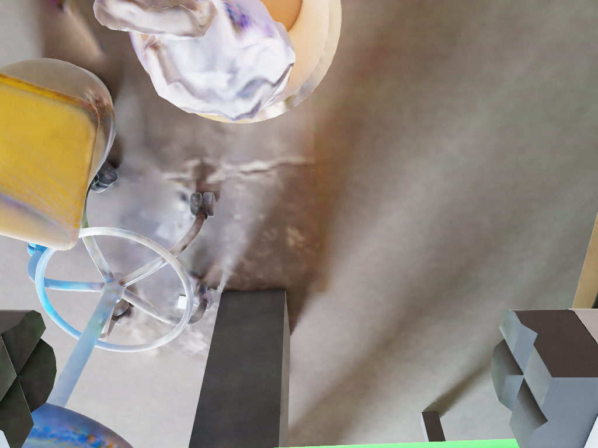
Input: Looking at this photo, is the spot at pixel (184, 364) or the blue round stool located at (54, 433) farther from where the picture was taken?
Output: The spot at pixel (184, 364).
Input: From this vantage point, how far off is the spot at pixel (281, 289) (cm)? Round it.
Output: 111 centimeters.
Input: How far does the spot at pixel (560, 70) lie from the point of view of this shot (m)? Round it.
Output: 0.88 meters.
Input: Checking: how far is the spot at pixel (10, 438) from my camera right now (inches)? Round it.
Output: 3 inches.
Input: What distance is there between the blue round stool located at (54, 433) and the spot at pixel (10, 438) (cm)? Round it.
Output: 50 centimeters.
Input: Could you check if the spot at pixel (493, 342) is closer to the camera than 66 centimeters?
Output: No.
